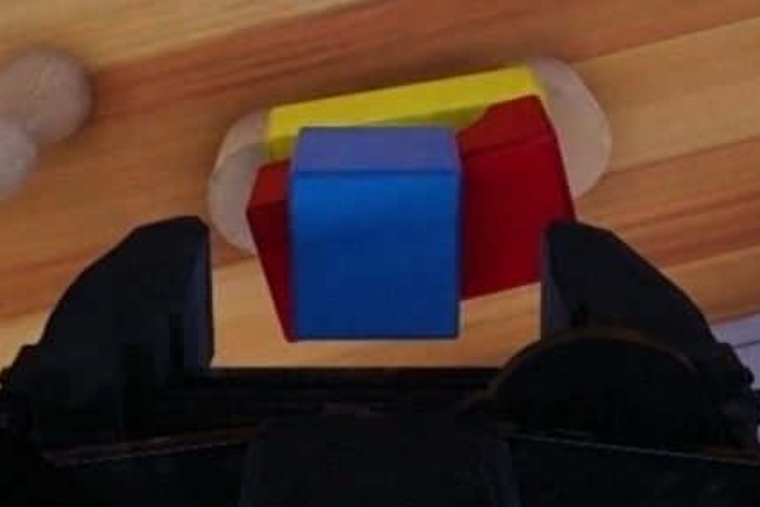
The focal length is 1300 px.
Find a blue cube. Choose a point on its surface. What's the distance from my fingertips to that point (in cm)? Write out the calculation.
Where the fingertips would meet: at (375, 285), depth: about 21.2 cm
Blue cube: at (384, 259), depth: about 21.8 cm
Ahead = object depth - fingertip depth = 21.8 - 21.2 = 0.6 cm
Right of the fingertips: about 0.1 cm
Down from the fingertips: about -0.4 cm
Total distance = sqrt(ahead^2 + right^2 + down^2) = sqrt(0.6^2 + 0.1^2 + (-0.4)^2) = 0.7 cm
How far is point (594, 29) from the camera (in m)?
0.33
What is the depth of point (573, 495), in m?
0.15
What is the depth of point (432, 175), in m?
0.21
